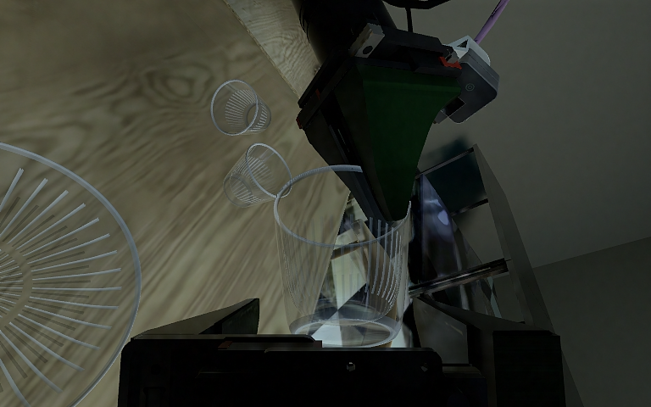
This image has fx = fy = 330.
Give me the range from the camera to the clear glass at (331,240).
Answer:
0.159 meters
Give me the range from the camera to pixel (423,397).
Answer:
0.088 meters
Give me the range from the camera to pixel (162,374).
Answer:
0.099 meters
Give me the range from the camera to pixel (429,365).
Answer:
0.089 meters
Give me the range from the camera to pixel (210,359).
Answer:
0.102 meters
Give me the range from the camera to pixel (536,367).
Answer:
0.105 meters
